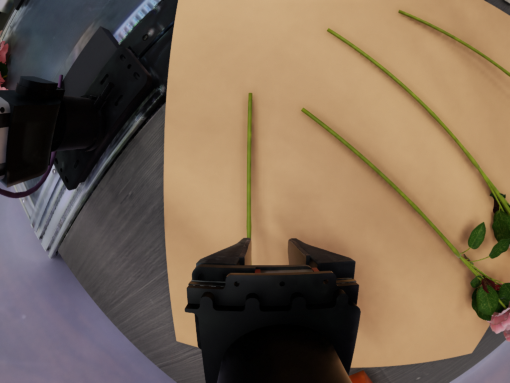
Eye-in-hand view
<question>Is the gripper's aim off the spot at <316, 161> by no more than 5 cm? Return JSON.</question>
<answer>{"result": false}</answer>
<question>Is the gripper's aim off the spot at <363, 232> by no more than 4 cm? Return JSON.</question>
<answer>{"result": false}</answer>
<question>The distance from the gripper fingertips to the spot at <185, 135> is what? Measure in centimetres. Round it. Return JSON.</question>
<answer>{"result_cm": 15}</answer>
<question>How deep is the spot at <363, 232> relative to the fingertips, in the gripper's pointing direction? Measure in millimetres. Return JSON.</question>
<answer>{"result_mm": 45}</answer>
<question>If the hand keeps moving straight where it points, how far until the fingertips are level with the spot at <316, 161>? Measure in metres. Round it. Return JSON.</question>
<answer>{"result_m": 0.04}</answer>
